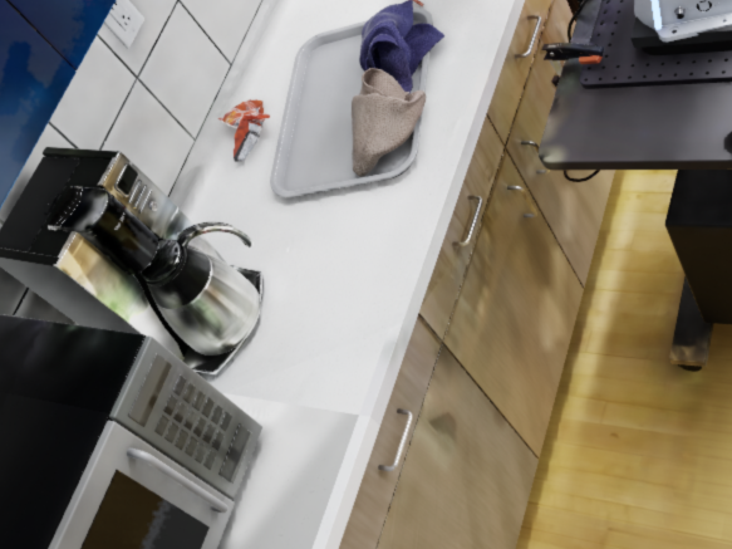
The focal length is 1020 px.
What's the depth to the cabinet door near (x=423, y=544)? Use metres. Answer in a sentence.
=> It's roughly 1.80 m from the lens.
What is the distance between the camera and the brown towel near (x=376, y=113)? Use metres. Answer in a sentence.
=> Its depth is about 1.80 m.
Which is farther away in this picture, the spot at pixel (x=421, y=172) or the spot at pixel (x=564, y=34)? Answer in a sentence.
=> I think the spot at pixel (x=564, y=34).
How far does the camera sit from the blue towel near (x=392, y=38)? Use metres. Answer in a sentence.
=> It's roughly 1.88 m from the lens.
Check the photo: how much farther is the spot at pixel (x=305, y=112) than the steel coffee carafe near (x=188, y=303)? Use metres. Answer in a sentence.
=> My estimate is 0.34 m.
